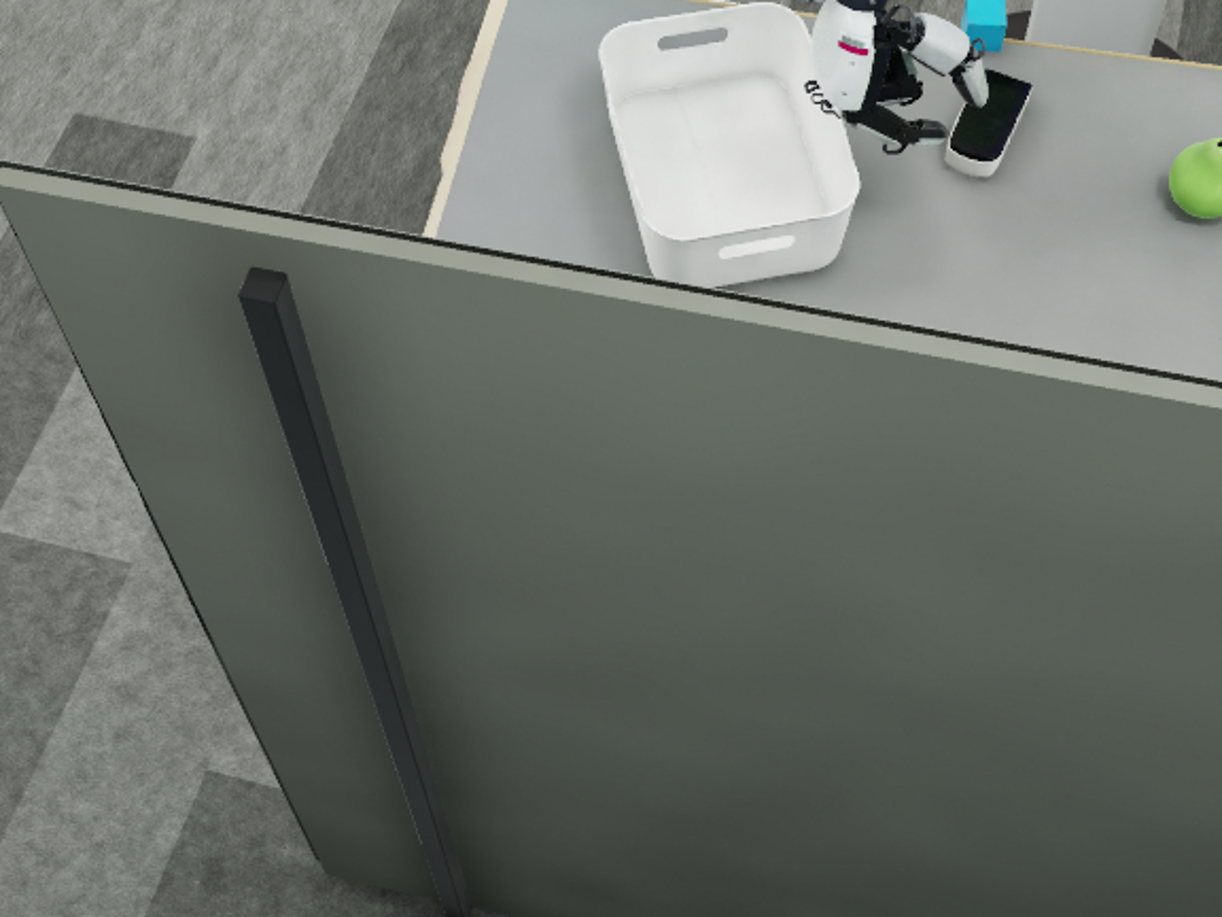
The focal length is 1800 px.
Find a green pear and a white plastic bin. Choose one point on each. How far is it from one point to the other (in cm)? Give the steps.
Green pear: pixel (1203, 177), depth ≈ 167.5 cm
White plastic bin: pixel (732, 126), depth ≈ 178.4 cm
Offset across the image ≈ 44.0 cm
Depth offset = 178.4 - 167.5 = 10.9 cm
Distance = sqrt(offset across the image^2 + depth offset^2) = sqrt(44.0^2 + 10.9^2) = 45.3 cm
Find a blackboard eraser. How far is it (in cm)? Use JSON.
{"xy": [996, 124], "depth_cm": 175.2}
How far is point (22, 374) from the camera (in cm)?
259.0
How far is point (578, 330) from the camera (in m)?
1.096
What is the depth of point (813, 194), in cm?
173.7
